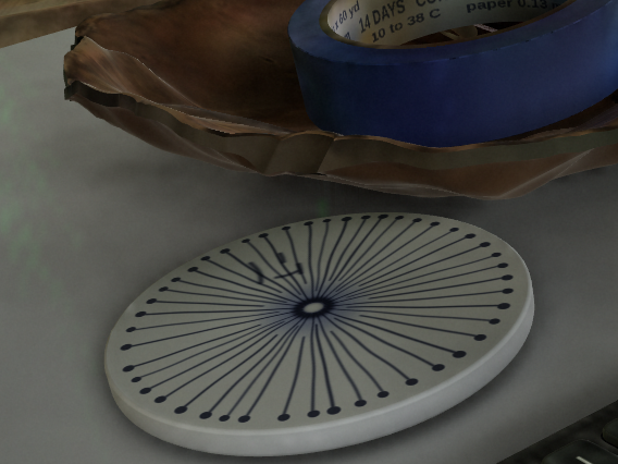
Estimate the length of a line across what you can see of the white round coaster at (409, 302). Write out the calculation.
Physical size ≈ 10.0 cm
Opposite edges: (107, 381), (532, 287)
Size in the image = sqrt((532 - 107)^2 + (381 - 287)^2) = 435 px
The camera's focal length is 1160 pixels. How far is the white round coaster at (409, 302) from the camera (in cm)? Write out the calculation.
Distance from the camera = focal length * physical size / size in the image = 1160 * 10.0 / 435 = 26.7 cm
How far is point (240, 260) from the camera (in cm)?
31.3
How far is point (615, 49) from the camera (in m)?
0.296
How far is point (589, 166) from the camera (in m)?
0.304
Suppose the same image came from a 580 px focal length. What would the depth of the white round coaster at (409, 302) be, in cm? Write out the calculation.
Distance from the camera = focal length * physical size / size in the image = 580 * 10.0 / 435 = 13.3 cm
